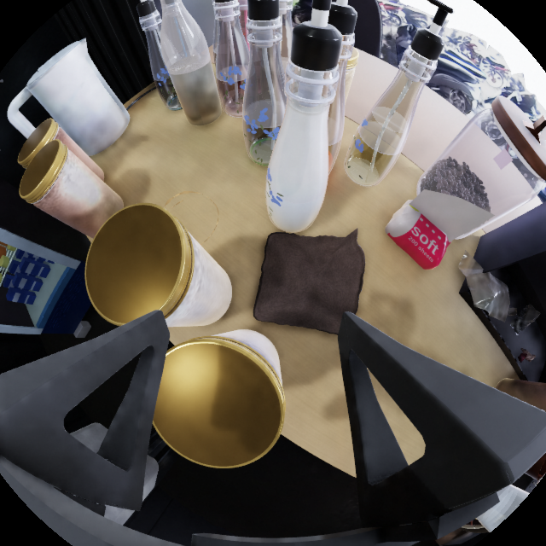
<question>What's the length of the vector from the white kettle at (92, 119) to the white pump bottle at (300, 144), in millimetres?</question>
<answer>441 mm</answer>
<question>Which is farther from the spot the photo was taken from, the dark brown cloth at (327, 281) or the white pump bottle at (300, 144)?</question>
<answer>the dark brown cloth</answer>
<question>Along the viewing direction, how far away is the point at (115, 186), in millimetres?</question>
<answer>345 mm</answer>
<question>Is the point at (91, 211) nearer the camera than the point at (82, 176), or is it the reverse?</question>
<answer>the point at (82, 176)</answer>
